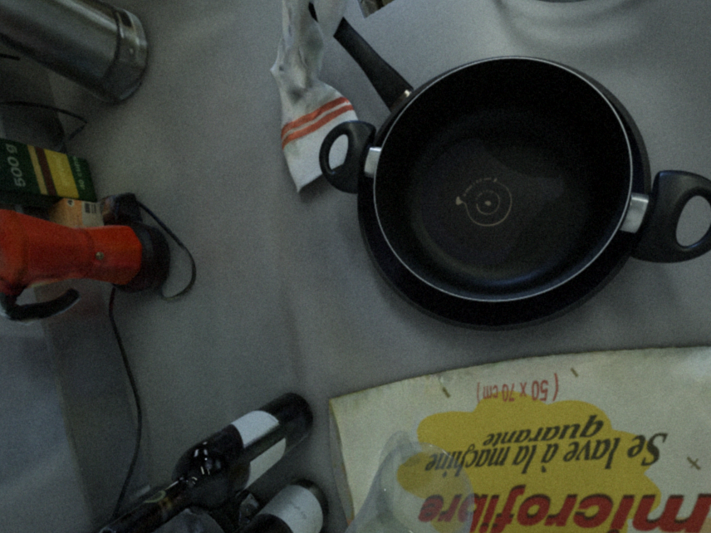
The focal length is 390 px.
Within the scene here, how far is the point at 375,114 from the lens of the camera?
55.2 cm

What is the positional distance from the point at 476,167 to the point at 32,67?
893 mm

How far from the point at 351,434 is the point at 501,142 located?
0.445m

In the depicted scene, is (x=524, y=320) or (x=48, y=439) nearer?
(x=524, y=320)

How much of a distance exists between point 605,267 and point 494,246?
0.121 meters

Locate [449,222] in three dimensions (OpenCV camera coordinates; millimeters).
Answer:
(123, -58, 506)

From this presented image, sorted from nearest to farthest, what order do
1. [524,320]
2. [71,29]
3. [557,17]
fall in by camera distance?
[524,320] < [557,17] < [71,29]

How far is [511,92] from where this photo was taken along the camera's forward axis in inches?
17.76

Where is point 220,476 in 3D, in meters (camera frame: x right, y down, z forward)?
(-0.139, 0.217, 0.399)

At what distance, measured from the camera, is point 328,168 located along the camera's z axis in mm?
452

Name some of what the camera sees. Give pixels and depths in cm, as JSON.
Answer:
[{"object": "wine bottle", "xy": [259, 444], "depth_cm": 46.0}, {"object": "dark frying pan", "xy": [482, 196], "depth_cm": 49.1}, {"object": "black pot", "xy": [541, 133], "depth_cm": 46.6}, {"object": "red moka pot", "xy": [59, 248], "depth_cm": 52.9}, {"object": "white towel", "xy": [302, 67], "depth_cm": 51.6}]

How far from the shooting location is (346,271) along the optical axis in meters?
0.566

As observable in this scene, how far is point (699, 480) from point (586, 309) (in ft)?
0.678

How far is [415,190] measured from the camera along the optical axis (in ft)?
1.706

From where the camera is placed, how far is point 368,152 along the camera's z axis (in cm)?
44.5

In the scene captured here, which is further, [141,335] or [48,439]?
[141,335]

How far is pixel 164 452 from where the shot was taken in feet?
2.262

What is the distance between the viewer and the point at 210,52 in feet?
2.154
